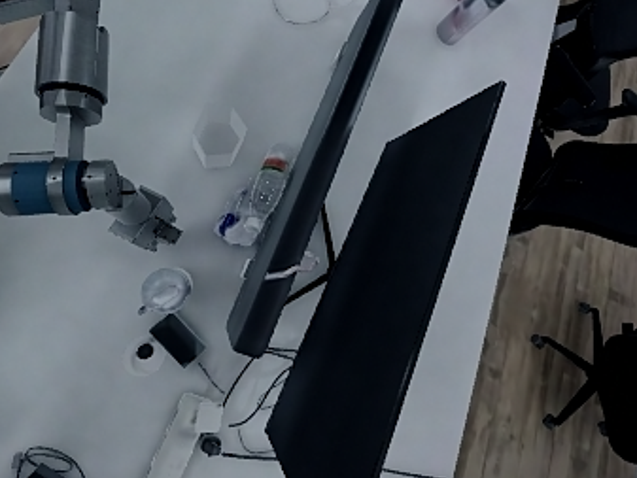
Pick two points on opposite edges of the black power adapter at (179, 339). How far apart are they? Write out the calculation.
Physical size ≈ 9.8 cm
Opposite edges: (160, 321), (196, 356)
Apparent size = √((196 - 160)² + (356 - 321)²) = 50 px
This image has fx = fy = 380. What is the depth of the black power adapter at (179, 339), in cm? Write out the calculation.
Depth = focal length · physical size / apparent size = 380 · 9.8 / 50 = 74.5 cm
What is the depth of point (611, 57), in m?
1.395
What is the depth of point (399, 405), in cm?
41.8
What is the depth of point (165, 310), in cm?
62.0
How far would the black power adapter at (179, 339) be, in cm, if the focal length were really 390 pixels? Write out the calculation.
Depth = focal length · physical size / apparent size = 390 · 9.8 / 50 = 76.4 cm
